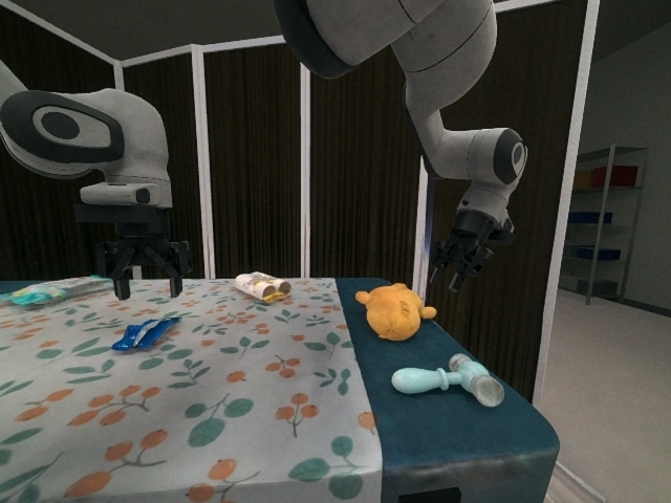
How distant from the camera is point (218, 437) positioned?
24.5cm

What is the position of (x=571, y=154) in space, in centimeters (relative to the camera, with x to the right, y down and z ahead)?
(84.8, -34.8, 85.3)

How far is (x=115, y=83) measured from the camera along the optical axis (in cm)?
122.1

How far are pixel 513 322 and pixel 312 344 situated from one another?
957 millimetres

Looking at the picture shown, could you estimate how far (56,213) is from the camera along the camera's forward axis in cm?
103.8

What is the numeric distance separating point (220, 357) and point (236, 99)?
117.8cm

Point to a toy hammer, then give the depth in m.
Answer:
(403, 379), 0.306 m

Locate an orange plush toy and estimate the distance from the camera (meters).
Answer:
(397, 320), 0.430 meters

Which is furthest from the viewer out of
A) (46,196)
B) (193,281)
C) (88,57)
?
(88,57)

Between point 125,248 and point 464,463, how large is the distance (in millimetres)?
563

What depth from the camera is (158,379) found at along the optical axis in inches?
13.00

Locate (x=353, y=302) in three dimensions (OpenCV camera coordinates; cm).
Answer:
(5.0, 13.9, 65.1)

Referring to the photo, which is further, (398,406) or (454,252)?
(454,252)

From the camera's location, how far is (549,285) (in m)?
0.926

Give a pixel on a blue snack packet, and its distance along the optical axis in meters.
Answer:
(153, 329), 0.428 meters

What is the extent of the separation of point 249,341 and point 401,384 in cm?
27.6

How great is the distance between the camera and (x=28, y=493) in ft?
0.636

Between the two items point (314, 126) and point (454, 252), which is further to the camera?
point (314, 126)

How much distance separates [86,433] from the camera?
0.248 metres

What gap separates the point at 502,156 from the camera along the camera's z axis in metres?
0.427
